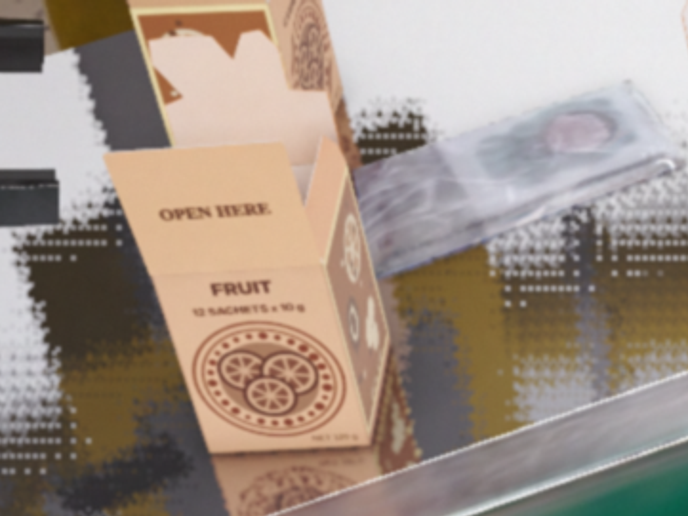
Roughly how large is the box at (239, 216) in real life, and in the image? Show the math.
Actual span ≈ 18.3 cm
Endpoints: (192, 36), (301, 449)
Span in the image = sqrt((301 - 192)^2 + (449 - 36)^2) = 427 px
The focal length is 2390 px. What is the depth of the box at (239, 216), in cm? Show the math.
Distance = focal length * actual span / span in the image = 2390 * 18.3 / 427 = 102.4 cm
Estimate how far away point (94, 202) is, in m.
1.205
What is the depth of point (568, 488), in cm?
100.8
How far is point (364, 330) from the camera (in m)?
1.042
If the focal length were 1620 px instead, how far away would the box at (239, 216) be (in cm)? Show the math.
Distance = focal length * actual span / span in the image = 1620 * 18.3 / 427 = 69.4 cm
